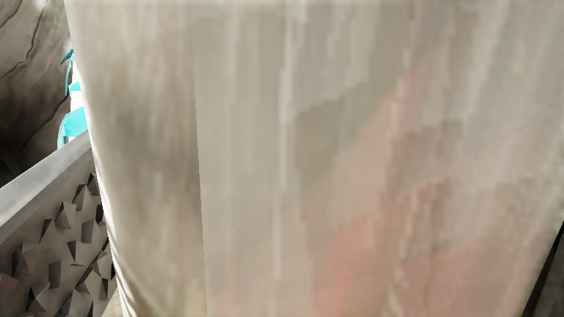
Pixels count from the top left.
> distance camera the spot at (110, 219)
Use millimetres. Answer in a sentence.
The z-distance from the camera to the spot at (110, 219) is 41 millimeters.
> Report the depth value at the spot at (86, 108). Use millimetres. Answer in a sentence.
The camera sees the spot at (86, 108) at a depth of 36 millimeters.
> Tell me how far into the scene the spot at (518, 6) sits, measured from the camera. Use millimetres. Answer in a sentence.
Relative to the camera, the spot at (518, 6) sits at a depth of 22 millimeters.
